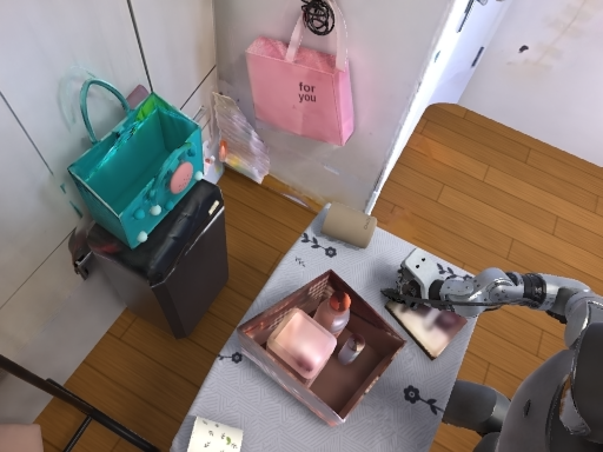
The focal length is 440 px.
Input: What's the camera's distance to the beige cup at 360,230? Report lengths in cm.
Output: 93.0 cm, roughly.
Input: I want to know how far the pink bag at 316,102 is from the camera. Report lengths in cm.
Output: That's 132.4 cm.
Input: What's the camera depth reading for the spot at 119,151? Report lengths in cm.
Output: About 107.3 cm.
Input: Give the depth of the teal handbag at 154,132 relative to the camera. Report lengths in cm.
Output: About 118.1 cm.
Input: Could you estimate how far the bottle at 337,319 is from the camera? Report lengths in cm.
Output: I'd say 74.0 cm.
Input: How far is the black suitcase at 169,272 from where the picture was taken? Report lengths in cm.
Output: It's 112.9 cm away.
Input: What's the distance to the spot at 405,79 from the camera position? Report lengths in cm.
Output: I'd estimate 122.8 cm.
